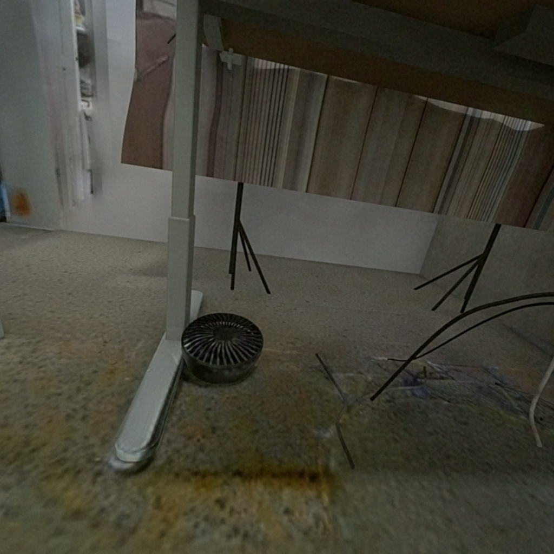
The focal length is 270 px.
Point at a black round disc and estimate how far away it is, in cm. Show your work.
Location: (206, 356)
Endpoints: (181, 348), (262, 348)
Span in the image = 262 - 181 = 81 px
Real span ≈ 19.3 cm
Depth = focal length · real span / span in the image = 270 · 19.3 / 81 = 64.3 cm
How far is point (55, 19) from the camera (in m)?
1.297
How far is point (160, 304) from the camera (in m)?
0.965
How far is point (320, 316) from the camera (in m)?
1.074
